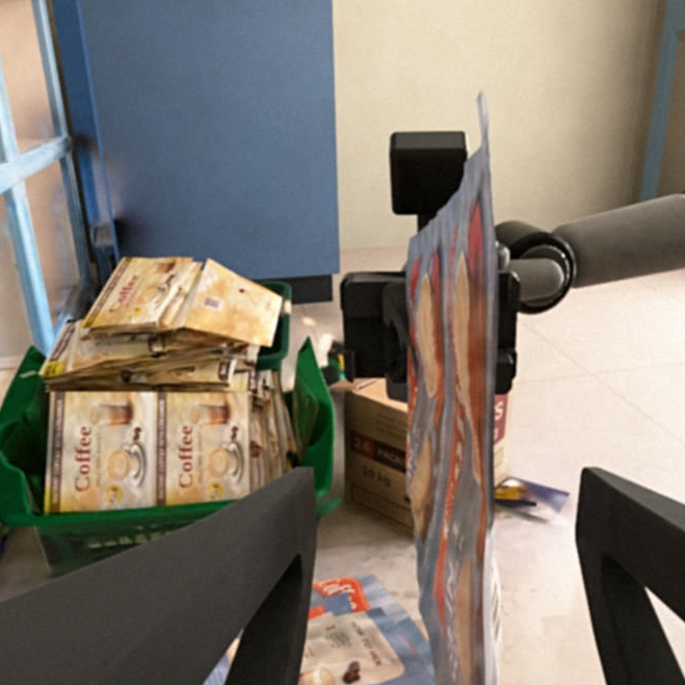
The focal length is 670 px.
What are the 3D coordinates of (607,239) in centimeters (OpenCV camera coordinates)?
(20.2, -7.8, 48.8)

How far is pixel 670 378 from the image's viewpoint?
1.544 meters

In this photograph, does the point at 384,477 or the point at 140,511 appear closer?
the point at 140,511

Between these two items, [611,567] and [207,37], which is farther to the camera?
[207,37]

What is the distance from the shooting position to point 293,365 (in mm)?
1693

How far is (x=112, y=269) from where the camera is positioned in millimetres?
1920

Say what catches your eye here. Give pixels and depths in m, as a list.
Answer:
- blue coffee sachet strip [460, 654]: 0.133 m

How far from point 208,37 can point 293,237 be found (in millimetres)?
579

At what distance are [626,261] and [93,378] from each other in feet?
2.344

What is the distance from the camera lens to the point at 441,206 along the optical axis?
36.3 centimetres

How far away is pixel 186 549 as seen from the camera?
0.066 metres

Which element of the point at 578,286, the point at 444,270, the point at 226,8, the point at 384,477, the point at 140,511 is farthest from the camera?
the point at 226,8

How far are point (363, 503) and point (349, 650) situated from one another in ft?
2.428

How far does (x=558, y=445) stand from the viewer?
50.32 inches

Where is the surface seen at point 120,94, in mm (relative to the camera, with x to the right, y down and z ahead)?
(-577, -653, 1822)

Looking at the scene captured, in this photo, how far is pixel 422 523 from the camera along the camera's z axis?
24.1cm

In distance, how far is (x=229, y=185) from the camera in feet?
6.413

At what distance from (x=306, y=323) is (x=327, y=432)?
40.88 inches
